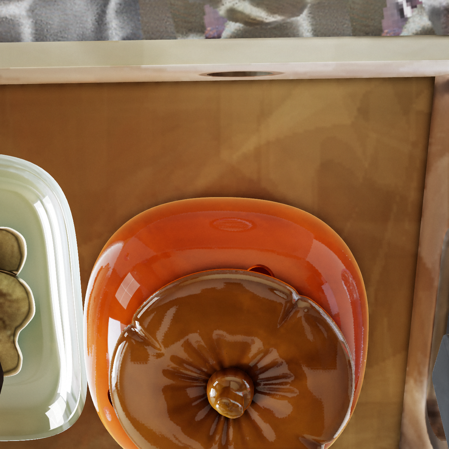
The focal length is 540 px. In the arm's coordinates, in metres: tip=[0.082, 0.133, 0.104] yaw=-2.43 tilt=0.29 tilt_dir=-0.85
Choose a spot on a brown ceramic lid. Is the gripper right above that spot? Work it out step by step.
Brown ceramic lid: pixel (248, 337)
Where the gripper would land: (218, 322)
Error right in the image ≈ 0.007 m
Error up in the image ≈ -0.004 m
Image right, in the arm's axes = (cos(yaw), sin(yaw)) = (cos(-2.43), sin(-2.43)) = (-0.757, -0.653)
Image up, in the arm's axes = (-sin(yaw), cos(yaw)) = (0.653, -0.757)
Move = error right × image right + error up × image up = 0.007 × (-0.757, -0.653) + (-0.004) × (0.653, -0.757) = (-0.008, -0.002) m
Goal = tip + move = (0.082, 0.133) + (-0.008, -0.002) = (0.074, 0.131) m
Length of the move = √((-0.008)² + (-0.002)²) = 0.008 m
Lined up (within 0.02 m)? 0.008 < 0.02, so yes
